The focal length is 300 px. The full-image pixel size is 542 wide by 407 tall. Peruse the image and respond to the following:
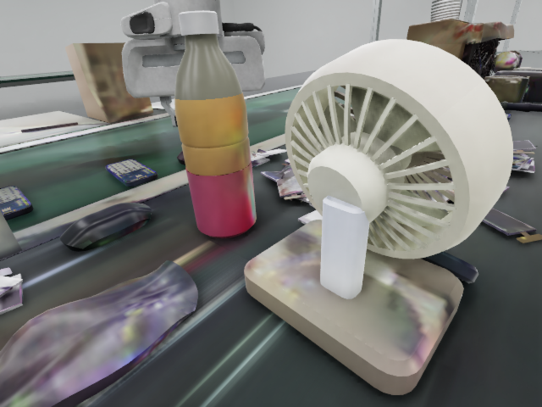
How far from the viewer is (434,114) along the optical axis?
12.4 centimetres

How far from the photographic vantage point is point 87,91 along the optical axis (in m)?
0.81

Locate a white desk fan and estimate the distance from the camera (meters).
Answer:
(347, 177), 0.153 meters

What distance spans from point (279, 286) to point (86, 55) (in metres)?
0.85

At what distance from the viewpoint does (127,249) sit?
29.2 cm

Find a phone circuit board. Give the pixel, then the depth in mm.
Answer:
(141, 173), 460 mm

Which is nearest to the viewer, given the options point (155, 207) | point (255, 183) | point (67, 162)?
point (155, 207)

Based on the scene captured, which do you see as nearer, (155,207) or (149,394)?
(149,394)

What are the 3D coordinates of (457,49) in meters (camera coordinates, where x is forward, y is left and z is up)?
(0.752, -0.475, 0.391)

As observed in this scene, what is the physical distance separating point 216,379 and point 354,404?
0.255 feet

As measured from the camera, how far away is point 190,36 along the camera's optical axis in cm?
23.0

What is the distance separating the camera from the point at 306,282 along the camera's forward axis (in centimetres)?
20.1

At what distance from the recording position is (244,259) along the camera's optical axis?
0.27m

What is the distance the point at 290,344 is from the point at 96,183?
40.8 centimetres

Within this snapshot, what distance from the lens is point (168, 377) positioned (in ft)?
0.57

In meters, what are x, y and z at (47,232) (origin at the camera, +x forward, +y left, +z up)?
(0.327, 0.247, -0.032)

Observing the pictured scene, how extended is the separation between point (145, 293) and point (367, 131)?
7.29 inches

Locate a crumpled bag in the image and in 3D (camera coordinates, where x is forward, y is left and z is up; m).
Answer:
(76, 333), at (0.179, 0.118, -0.079)

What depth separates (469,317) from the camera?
0.660ft

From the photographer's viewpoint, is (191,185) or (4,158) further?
(4,158)
